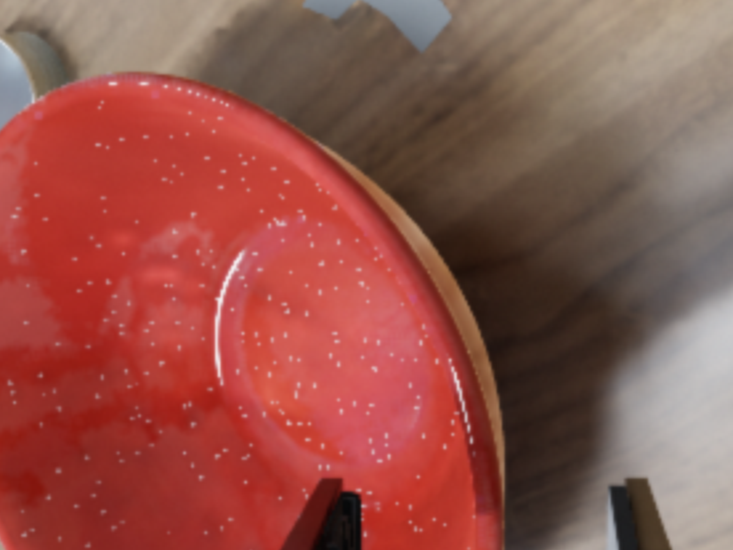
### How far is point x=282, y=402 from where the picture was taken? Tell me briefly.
I'd say 26.2cm.

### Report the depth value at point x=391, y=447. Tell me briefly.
Its depth is about 24.3cm.

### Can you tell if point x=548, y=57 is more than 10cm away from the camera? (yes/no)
yes

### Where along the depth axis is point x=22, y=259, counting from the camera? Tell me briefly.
24.1cm.

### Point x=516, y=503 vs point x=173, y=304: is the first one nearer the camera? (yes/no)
yes

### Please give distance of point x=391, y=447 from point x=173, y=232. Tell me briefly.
Around 8.2cm, point to point.

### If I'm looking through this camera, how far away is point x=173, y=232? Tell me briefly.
The depth is 25.1cm.

